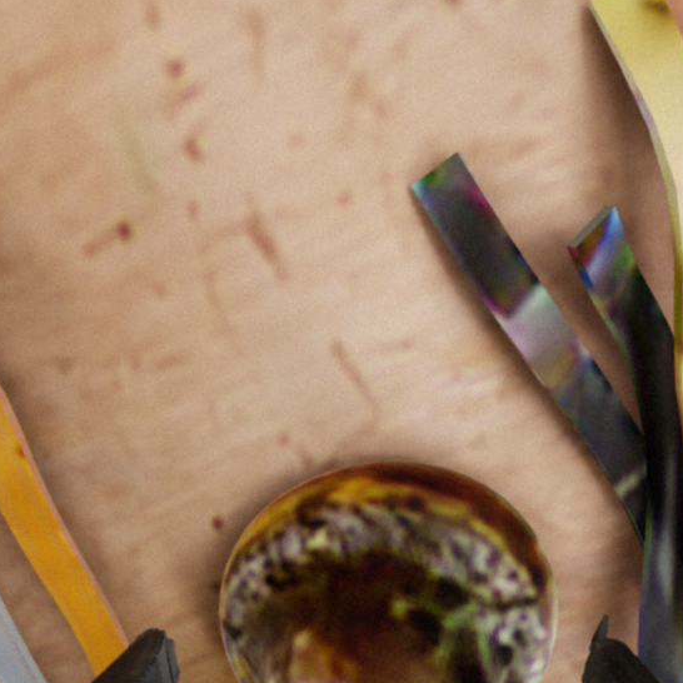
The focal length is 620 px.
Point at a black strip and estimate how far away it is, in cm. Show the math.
Location: (582, 407)
Edge pixels: (435, 167), (646, 500)
Span in pixels = sqrt((646 - 435)^2 + (500 - 167)^2) = 394 px
Actual span: about 6.9 cm
Depth = focal length * actual span / span in pixels = 620 * 6.9 / 394 = 10.9 cm
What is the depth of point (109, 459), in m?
0.118
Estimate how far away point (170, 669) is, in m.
0.097
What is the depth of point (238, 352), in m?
0.112
